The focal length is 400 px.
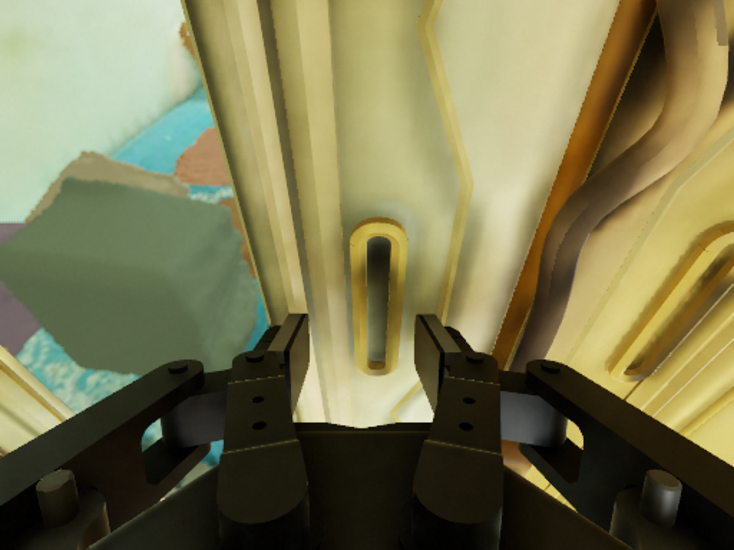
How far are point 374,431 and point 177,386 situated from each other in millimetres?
49

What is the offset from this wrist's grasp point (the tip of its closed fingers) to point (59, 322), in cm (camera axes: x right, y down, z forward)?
(-11.9, -0.6, 0.8)

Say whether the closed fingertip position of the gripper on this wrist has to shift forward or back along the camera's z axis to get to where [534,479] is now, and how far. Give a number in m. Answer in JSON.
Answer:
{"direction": "forward", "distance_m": 0.123}

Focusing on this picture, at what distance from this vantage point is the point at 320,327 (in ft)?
0.529

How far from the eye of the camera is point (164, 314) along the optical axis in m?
0.146

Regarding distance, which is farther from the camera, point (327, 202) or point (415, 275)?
point (415, 275)

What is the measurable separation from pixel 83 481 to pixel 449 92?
0.368ft

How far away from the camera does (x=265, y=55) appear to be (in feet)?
0.309

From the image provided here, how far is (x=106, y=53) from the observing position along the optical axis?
0.275 ft

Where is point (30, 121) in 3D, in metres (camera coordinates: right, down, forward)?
(-0.081, -0.037, 0.097)

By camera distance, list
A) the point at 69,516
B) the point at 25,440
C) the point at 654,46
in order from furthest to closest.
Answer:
the point at 25,440 > the point at 654,46 > the point at 69,516

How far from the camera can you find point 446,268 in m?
0.140

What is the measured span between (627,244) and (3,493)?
162mm

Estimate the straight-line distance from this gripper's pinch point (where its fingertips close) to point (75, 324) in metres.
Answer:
0.113

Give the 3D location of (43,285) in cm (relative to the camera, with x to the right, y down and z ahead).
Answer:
(-11.4, 0.4, 14.3)

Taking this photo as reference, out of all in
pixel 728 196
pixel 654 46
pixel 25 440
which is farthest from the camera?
pixel 25 440

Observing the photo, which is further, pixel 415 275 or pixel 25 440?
pixel 25 440

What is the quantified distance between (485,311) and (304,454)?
3.98 inches

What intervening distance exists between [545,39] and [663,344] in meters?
0.131

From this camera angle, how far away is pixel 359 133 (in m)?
0.107

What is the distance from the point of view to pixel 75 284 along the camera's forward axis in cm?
14.0

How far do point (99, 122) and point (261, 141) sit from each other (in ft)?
0.122

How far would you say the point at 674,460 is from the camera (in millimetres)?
71

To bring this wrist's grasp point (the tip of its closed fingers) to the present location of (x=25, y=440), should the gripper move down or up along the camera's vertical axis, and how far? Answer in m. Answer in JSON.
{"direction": "down", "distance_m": 0.078}

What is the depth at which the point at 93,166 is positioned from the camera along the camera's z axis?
4.11 inches

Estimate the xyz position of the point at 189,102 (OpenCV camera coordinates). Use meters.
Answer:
(-0.039, -0.038, 0.089)

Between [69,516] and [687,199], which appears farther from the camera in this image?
[687,199]
